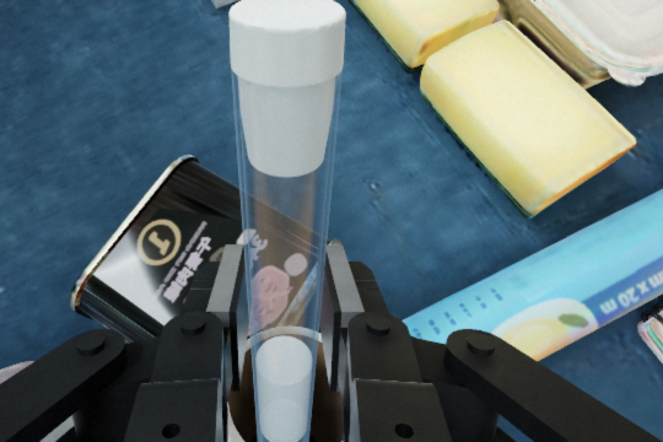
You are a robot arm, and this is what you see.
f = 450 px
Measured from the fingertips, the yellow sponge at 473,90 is 7.8 inches away.
